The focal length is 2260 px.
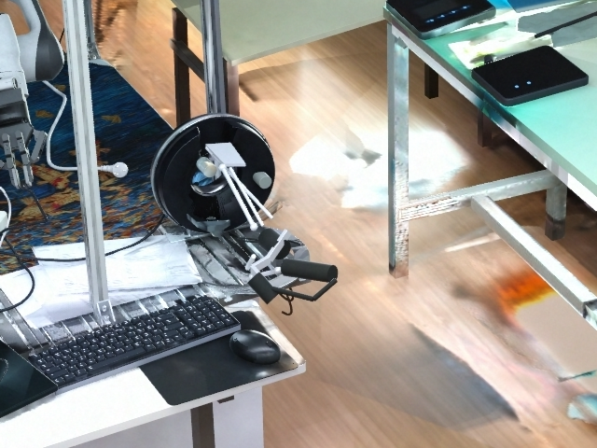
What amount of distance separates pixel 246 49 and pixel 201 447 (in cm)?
149.5

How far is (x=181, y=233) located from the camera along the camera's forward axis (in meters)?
4.547

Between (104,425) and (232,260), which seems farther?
(232,260)

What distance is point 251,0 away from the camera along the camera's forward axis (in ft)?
18.989

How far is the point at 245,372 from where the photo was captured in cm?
412.9

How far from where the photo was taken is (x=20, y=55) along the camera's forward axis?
176.28 inches

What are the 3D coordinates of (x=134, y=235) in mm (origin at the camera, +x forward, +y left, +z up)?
(4562, 331, -24)

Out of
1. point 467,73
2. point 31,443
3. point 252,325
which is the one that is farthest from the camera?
point 467,73

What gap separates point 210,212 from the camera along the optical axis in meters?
4.525

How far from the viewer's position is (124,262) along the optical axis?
4454 millimetres

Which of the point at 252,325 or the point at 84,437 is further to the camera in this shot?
the point at 252,325

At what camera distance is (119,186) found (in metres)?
4.744

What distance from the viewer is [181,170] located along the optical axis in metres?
4.415

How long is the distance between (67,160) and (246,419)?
704 millimetres

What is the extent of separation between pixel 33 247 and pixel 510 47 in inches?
53.45

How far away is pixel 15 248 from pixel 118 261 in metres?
0.226

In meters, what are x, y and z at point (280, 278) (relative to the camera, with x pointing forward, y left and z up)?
(4.388, 0.035, -0.106)
